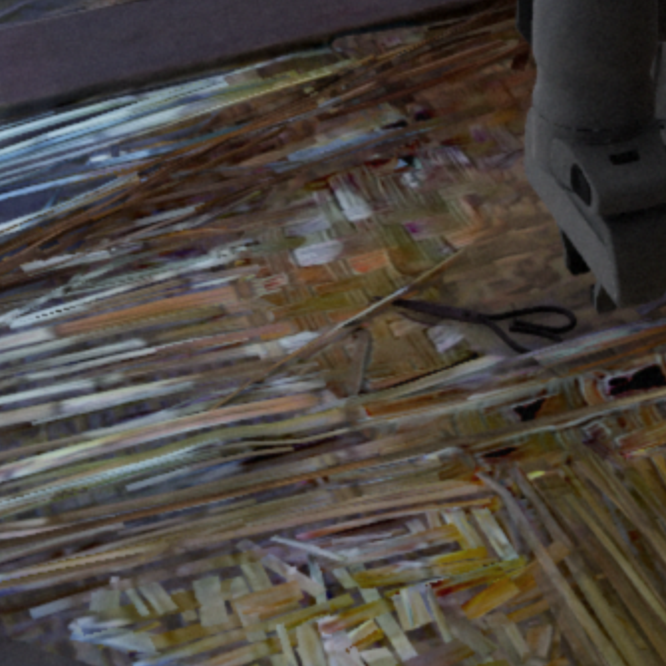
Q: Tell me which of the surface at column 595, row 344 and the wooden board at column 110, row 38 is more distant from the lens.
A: wooden board at column 110, row 38
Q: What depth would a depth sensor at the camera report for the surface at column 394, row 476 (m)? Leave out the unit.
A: 1.73
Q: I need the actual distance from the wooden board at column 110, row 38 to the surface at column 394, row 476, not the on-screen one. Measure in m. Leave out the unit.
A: 0.76
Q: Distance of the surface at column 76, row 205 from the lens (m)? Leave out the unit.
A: 2.04
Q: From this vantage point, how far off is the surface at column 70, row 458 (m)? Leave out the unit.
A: 1.76
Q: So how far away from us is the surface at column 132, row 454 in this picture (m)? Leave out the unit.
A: 1.76
